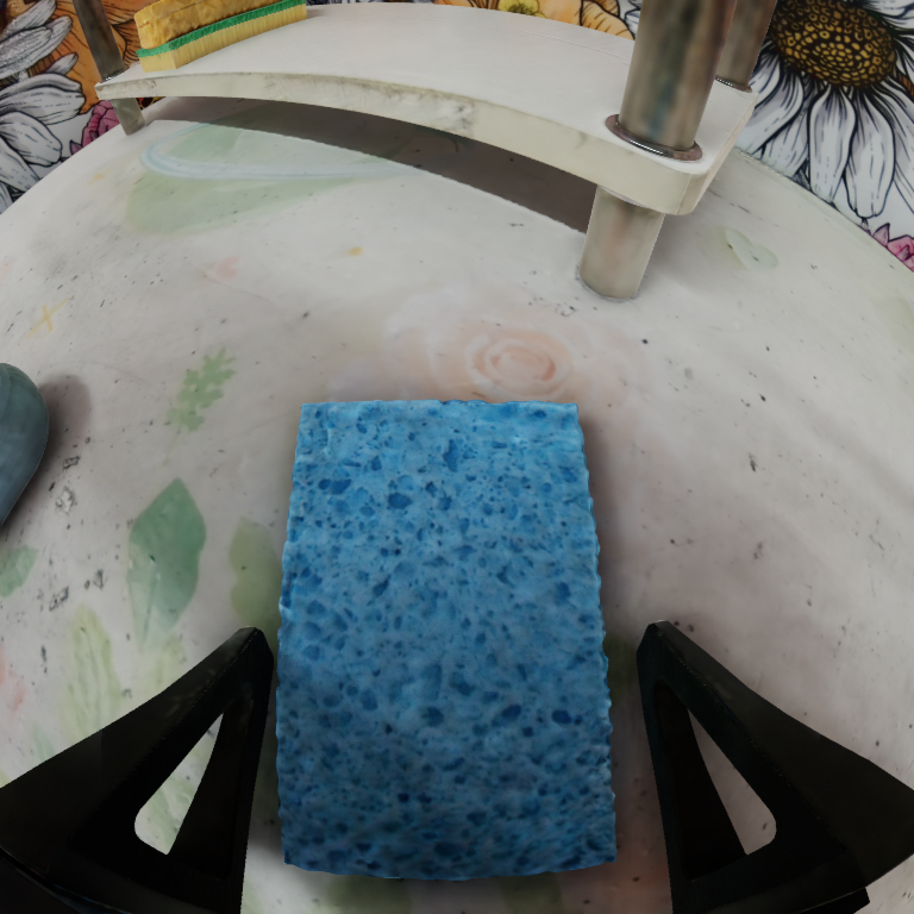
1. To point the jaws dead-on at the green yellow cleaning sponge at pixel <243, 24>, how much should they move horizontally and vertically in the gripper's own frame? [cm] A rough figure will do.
left 15 centimetres, up 26 centimetres
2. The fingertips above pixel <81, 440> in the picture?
no
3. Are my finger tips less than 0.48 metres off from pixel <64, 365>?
yes
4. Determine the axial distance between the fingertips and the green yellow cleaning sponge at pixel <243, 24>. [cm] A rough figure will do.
24 centimetres
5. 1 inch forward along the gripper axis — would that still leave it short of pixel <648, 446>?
yes
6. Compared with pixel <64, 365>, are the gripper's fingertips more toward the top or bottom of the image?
bottom
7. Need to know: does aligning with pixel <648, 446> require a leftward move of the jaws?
no
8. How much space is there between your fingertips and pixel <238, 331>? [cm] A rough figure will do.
14 centimetres
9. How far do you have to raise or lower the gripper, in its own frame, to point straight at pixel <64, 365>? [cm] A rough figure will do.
up 5 centimetres
